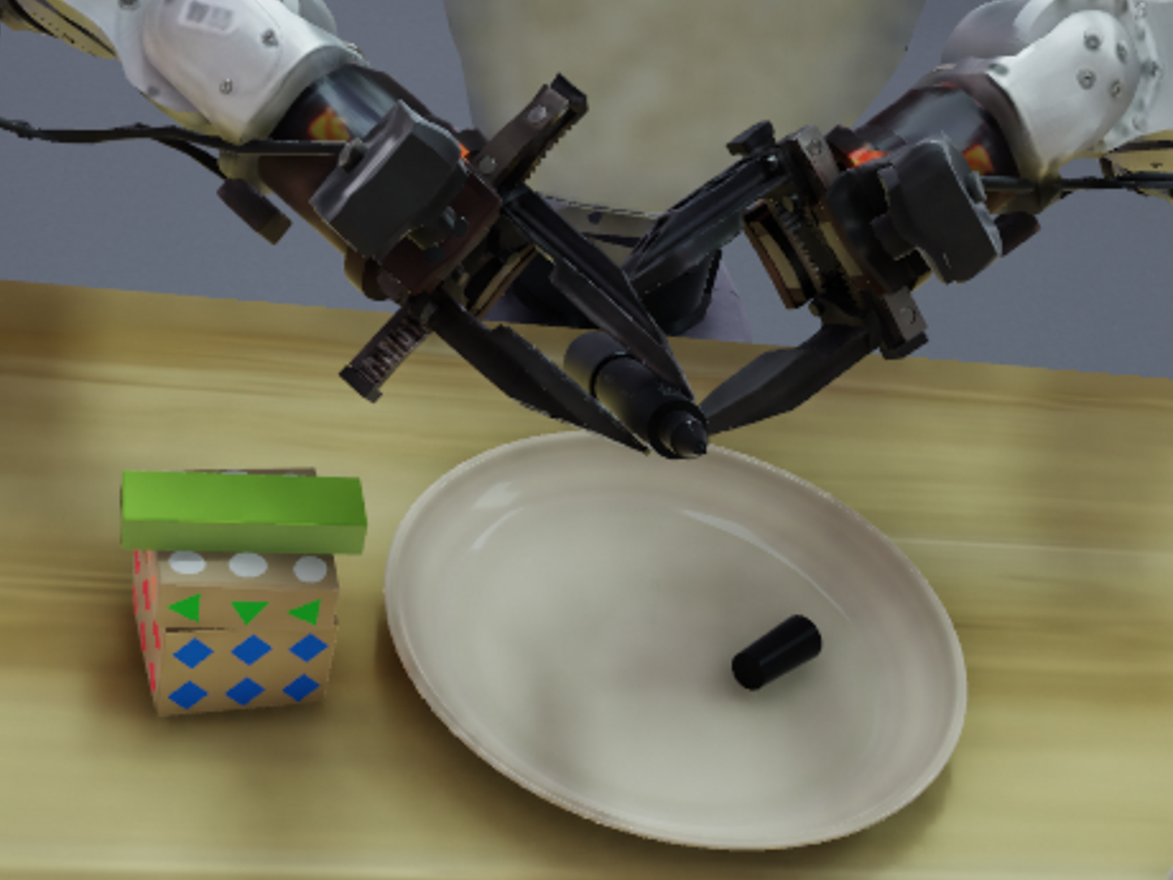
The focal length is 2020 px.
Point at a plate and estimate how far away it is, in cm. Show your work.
Position in the image: (636, 608)
Opposite edges: (390, 545), (958, 734)
Size in the image = √((958 - 390)² + (734 - 545)²) = 599 px
Physical size ≈ 19.6 cm
Depth = focal length · physical size / size in the image = 2020 · 19.6 / 599 = 66.1 cm
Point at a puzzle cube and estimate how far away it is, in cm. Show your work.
Position in the image: (223, 644)
Opposite edges: (138, 633), (336, 633)
Size in the image = 336 - 138 = 198 px
Physical size ≈ 6.5 cm
Depth = focal length · physical size / size in the image = 2020 · 6.5 / 198 = 66.3 cm
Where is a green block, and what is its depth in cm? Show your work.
Position in the image: (161, 503)
Opposite edges: (119, 509), (366, 515)
Size in the image = √((366 - 119)² + (515 - 509)²) = 247 px
Physical size ≈ 7.3 cm
Depth = focal length · physical size / size in the image = 2020 · 7.3 / 247 = 59.7 cm
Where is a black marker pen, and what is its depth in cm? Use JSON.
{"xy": [636, 386], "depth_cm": 55.9}
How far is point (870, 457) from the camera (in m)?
0.790
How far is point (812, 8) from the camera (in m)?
0.758
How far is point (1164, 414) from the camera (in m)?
0.848
